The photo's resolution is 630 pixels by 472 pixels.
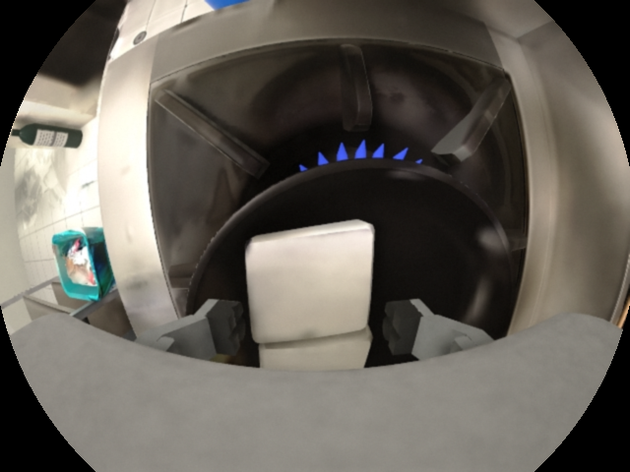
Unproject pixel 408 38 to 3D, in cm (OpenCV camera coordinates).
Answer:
(6.8, -14.3, 10.6)

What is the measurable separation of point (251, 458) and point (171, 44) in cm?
22.9

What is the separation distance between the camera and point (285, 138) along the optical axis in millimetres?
147

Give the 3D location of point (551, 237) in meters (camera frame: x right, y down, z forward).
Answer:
(0.237, 0.001, 0.131)

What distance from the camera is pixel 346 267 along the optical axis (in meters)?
0.09

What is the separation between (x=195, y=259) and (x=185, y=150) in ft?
0.26

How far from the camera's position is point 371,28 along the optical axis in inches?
4.12

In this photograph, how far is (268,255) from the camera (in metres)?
0.09

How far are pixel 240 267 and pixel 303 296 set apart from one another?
42 mm

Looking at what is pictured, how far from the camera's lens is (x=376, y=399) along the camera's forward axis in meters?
0.03

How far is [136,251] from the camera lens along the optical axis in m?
0.14

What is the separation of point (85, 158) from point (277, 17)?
1.68 meters

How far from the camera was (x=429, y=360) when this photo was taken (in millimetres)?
39

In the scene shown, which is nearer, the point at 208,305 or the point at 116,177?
the point at 208,305

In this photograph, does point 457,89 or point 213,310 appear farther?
point 457,89

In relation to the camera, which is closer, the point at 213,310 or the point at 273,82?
the point at 213,310

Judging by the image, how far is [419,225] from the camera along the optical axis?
11.3 centimetres
